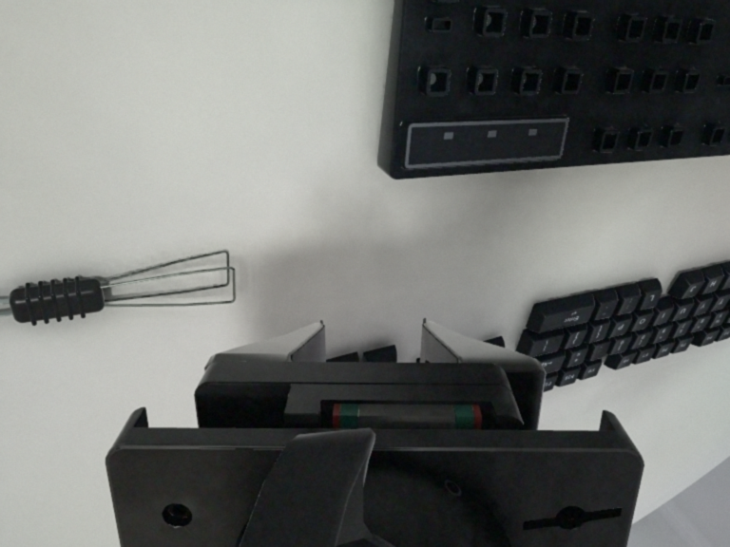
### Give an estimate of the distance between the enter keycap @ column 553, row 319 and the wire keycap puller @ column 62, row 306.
9.9 in

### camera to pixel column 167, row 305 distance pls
9.3 in

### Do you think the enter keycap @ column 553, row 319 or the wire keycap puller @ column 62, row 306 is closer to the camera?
the wire keycap puller

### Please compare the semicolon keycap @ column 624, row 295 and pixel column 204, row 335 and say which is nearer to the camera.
pixel column 204, row 335

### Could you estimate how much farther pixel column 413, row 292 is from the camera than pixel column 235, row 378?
6.8 in

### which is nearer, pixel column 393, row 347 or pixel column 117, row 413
pixel column 117, row 413

